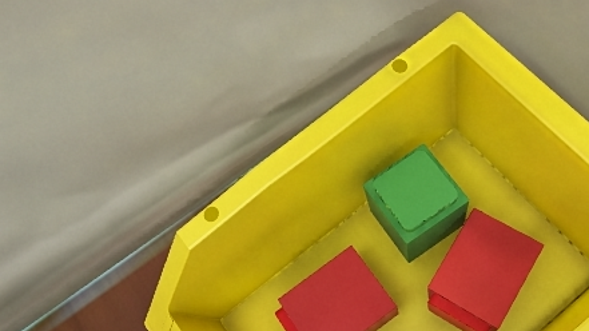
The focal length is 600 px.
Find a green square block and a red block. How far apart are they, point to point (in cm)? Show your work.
Green square block: pixel (417, 198), depth ≈ 23.6 cm
Red block: pixel (502, 255), depth ≈ 23.5 cm
Difference in the image plane ≈ 4.0 cm
Depth difference = 23.6 - 23.5 = 0.1 cm
Distance = sqrt(difference in the image plane^2 + depth difference^2) = sqrt(4.0^2 + 0.1^2) = 4.0 cm
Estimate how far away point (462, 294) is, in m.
0.232
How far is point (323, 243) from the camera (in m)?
0.279
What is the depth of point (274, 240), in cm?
24.6
